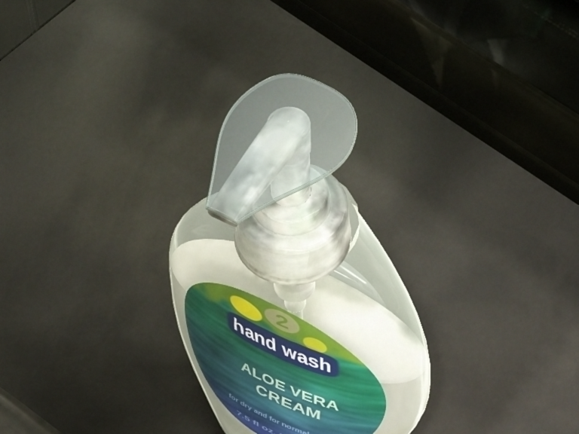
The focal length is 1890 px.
Which one is less deep in the scene, the spot at (38, 160) or the spot at (304, 384)?
=> The spot at (304, 384)
Distance of the spot at (170, 374) from camera < 0.4 metres?
=> No
distance from the spot at (22, 385) to the spot at (417, 110)? Roughly is fine.
=> 0.18 metres
What distance separates the spot at (22, 385) from the camera? Roughly is fine.
=> 0.62 metres
Estimate how far from the lens the spot at (417, 110) is. Roughly is fine.
=> 0.68 metres
Does the spot at (26, 145) fall at a range of less than 1 metre from the camera?
=> Yes
Based on this photo, what's the distance between the spot at (38, 160) and the spot at (170, 374)? Roughly is fine.
=> 0.10 metres
Work out how far the spot at (136, 417) is from the camera's viewpoint. Roughly is fine.
=> 0.61 metres
